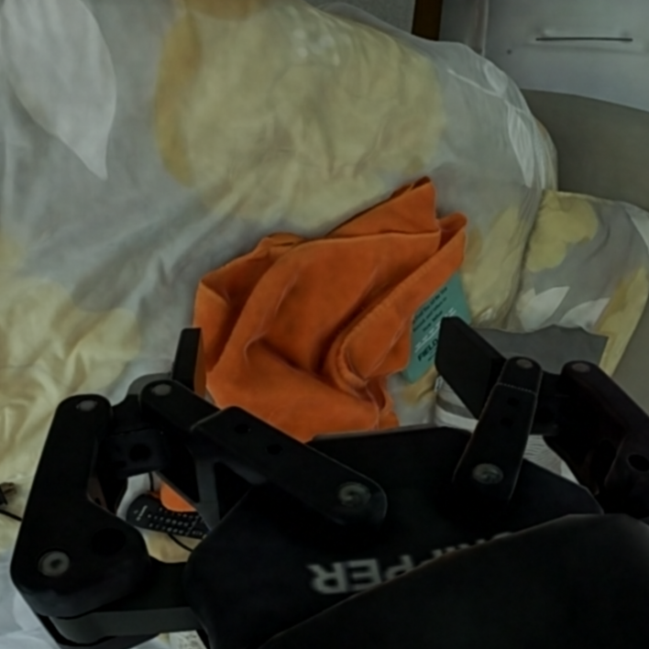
[request] Say whether point (208, 221) is left of the gripper. Return a boolean.
[reply] True
[request] Estimate the distance from the camera to point (208, 221). Report lengths in inches.
[reply] 17.2
[request] Would you say point (313, 238) is less than 33 inches from the gripper's fingertips? Return a boolean.
[reply] True
